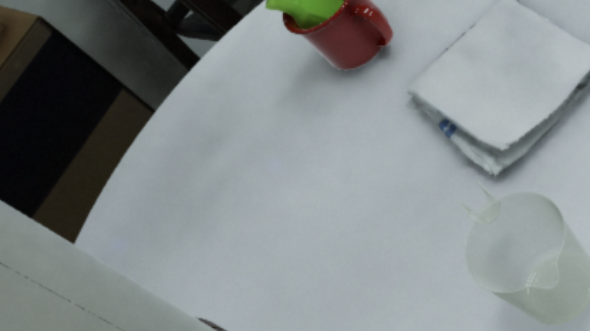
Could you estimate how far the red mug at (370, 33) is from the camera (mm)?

The estimated depth of the red mug at (370, 33) from the camera is 1029mm.

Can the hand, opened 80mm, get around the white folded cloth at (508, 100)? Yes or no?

No.

